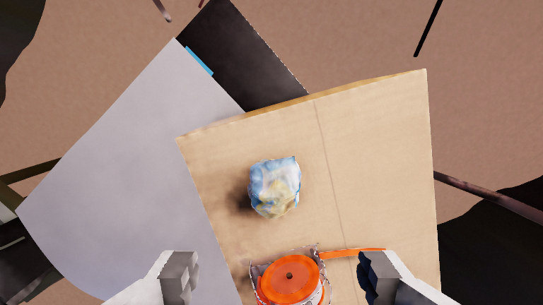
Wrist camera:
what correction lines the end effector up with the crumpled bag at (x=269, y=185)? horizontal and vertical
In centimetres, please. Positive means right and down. (-0.4, -1.4)
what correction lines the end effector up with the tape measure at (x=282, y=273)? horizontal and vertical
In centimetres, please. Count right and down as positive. (0.7, 8.2)
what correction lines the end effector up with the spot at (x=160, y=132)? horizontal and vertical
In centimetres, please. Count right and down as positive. (-16.7, -2.3)
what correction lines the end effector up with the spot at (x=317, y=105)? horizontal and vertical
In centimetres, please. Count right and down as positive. (3.5, -6.8)
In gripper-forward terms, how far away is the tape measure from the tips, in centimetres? 7.1
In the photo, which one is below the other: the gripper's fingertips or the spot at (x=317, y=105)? the gripper's fingertips
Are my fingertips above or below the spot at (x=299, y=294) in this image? above
